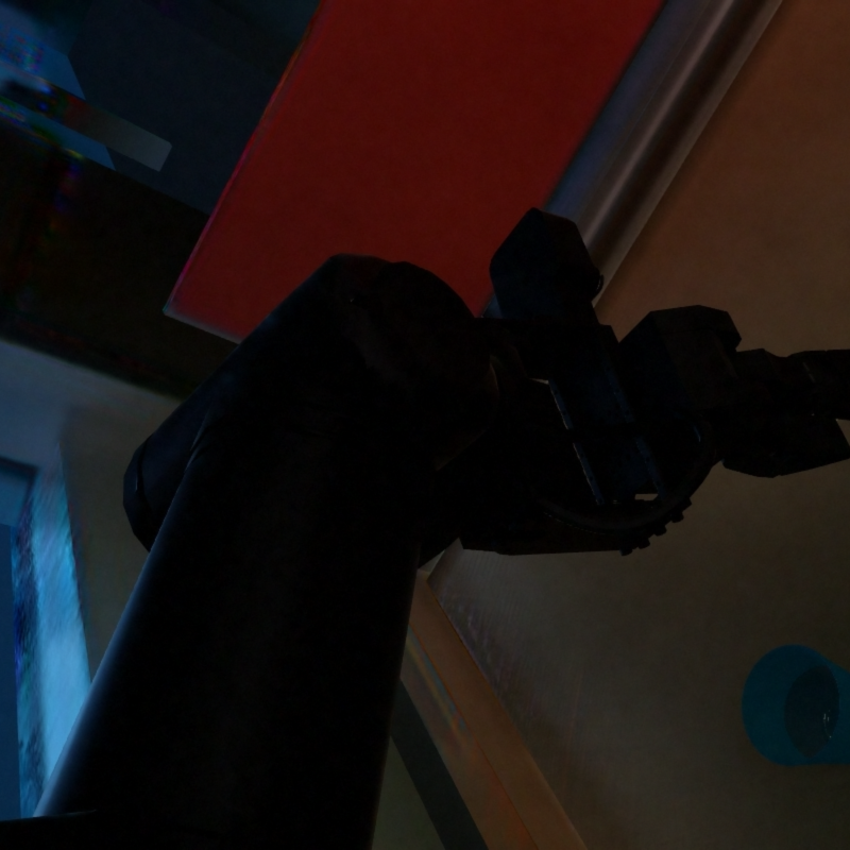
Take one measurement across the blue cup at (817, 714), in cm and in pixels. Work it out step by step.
Actual span ≈ 7.5 cm
Opposite edges: (817, 651), (817, 763)
Span in the image = 763 − 651 = 112 px
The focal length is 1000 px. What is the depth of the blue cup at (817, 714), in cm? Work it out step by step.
Depth = focal length × actual span / span in the image = 1000 × 7.5 / 112 = 67.0 cm
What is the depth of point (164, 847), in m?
0.17
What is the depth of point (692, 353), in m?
0.45
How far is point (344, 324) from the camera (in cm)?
29.5
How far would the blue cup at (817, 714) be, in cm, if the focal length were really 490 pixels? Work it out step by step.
Depth = focal length × actual span / span in the image = 490 × 7.5 / 112 = 32.8 cm
